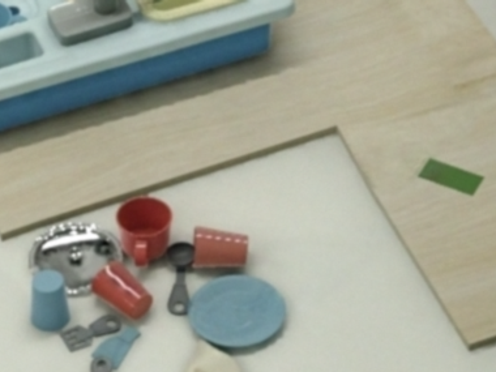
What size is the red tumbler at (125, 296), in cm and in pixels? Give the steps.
Actual size ≈ 6.3 cm
Edges: (99, 270), (143, 314)
Apparent size = √((143 - 99)² + (314 - 270)²) = 62 px
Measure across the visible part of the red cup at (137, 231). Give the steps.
Actual size ≈ 5.3 cm
Edges: (119, 231), (170, 231)
Apparent size = 170 - 119 = 51 px
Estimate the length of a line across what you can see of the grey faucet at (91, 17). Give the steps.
Actual size ≈ 8.8 cm
Edges: (51, 29), (130, 6)
Apparent size = √((130 - 51)² + (29 - 6)²) = 82 px
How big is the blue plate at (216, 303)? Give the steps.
Actual size ≈ 9.9 cm
Edges: (187, 311), (285, 311)
Apparent size = 285 - 187 = 98 px
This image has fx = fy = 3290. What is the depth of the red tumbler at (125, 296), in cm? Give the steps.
Distance = focal length × actual size / apparent size = 3290 × 6.3 / 62 = 334.3 cm
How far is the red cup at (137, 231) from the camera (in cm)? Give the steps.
Distance = focal length × actual size / apparent size = 3290 × 5.3 / 51 = 341.9 cm
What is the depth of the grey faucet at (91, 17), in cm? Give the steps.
Distance = focal length × actual size / apparent size = 3290 × 8.8 / 82 = 353.1 cm
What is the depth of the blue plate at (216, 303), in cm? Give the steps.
Distance = focal length × actual size / apparent size = 3290 × 9.9 / 98 = 332.4 cm
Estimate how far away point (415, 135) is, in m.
3.50
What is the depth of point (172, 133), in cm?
351.3
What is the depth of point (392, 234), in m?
3.42
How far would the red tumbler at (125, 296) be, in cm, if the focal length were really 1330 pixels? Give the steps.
Distance = focal length × actual size / apparent size = 1330 × 6.3 / 62 = 135.1 cm
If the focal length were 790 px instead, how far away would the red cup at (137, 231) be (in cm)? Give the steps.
Distance = focal length × actual size / apparent size = 790 × 5.3 / 51 = 82.1 cm
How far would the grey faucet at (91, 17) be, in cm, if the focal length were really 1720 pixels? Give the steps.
Distance = focal length × actual size / apparent size = 1720 × 8.8 / 82 = 184.6 cm
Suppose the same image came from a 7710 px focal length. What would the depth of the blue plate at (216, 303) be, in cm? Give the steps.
Distance = focal length × actual size / apparent size = 7710 × 9.9 / 98 = 778.9 cm
